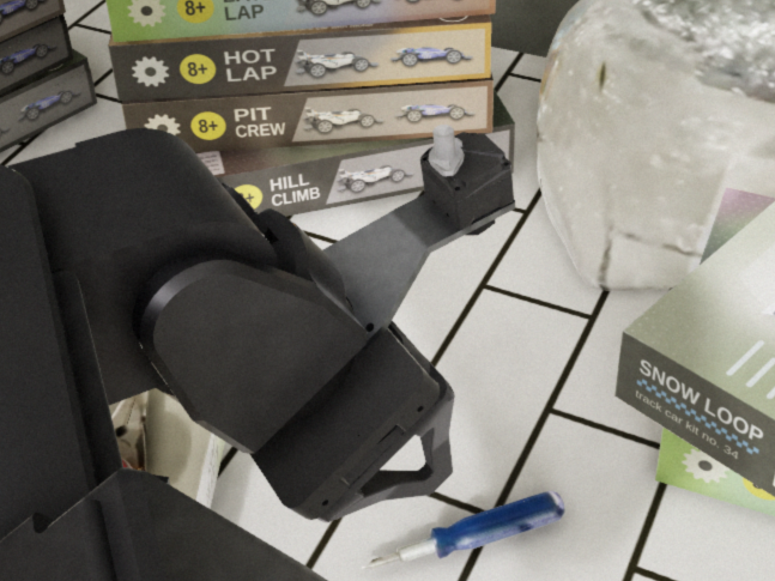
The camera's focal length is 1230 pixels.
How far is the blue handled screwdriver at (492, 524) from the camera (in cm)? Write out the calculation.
Physical span ≈ 9.9 cm
Edge pixels: (361, 567), (564, 502)
Span in the image = √((564 - 361)² + (567 - 502)²) = 213 px
Distance from the camera = focal length × physical span / span in the image = 1230 × 9.9 / 213 = 57.2 cm
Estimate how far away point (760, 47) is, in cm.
76.5
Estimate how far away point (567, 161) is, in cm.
76.3
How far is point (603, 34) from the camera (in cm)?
77.4
